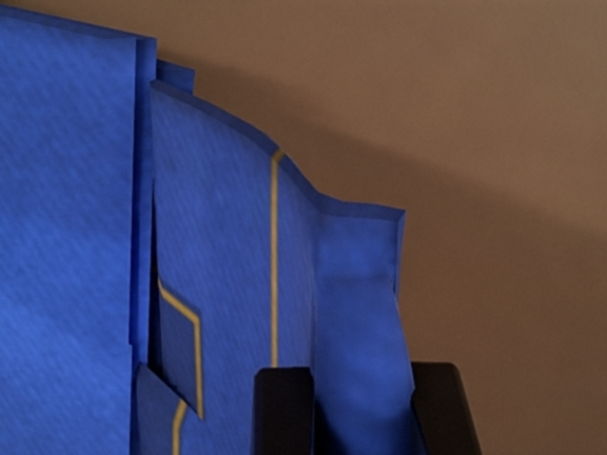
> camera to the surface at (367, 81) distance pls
10.1 inches
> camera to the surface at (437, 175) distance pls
10.6 inches
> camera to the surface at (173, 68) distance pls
7.8 inches
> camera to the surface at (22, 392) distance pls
9.4 inches
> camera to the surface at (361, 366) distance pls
4.7 inches
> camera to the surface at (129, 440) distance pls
9.0 inches
